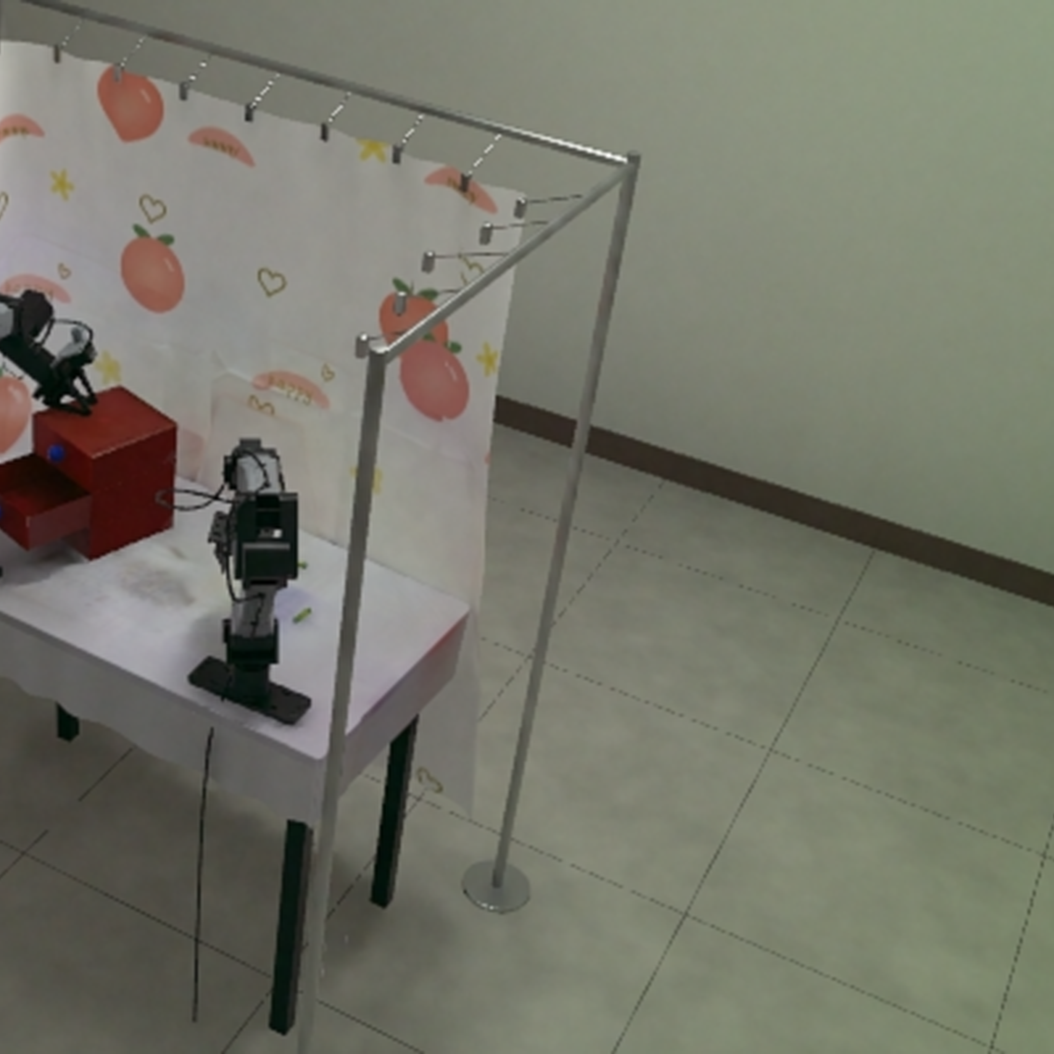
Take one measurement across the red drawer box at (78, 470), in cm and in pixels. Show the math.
Real size ≈ 26.9 cm
Endpoints: (59, 411), (106, 555)
Size in the image = sqrt((106 - 59)^2 + (555 - 411)^2) = 151 px
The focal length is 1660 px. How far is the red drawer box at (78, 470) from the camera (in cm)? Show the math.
Distance = focal length * real size / size in the image = 1660 * 26.9 / 151 = 295.7 cm
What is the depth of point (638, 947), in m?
3.274
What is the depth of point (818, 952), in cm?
329.1
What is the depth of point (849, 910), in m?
3.392
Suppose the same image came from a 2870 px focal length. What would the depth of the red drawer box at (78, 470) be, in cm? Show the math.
Distance = focal length * real size / size in the image = 2870 * 26.9 / 151 = 511.3 cm
